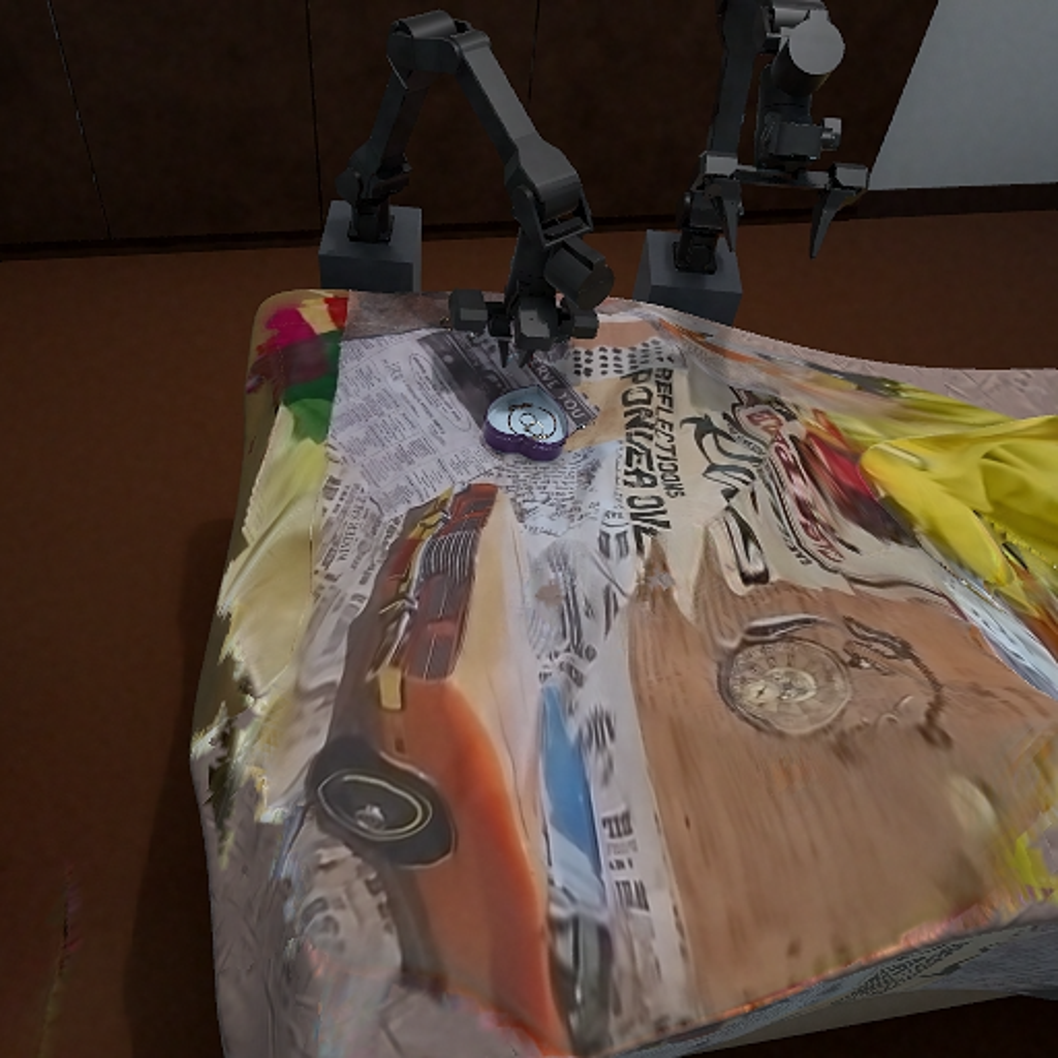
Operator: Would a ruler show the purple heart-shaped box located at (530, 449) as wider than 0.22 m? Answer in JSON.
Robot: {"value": false}
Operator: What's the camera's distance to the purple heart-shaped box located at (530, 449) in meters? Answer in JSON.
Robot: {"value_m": 1.23}
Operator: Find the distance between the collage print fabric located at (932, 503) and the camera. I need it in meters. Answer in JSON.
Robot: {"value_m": 1.34}
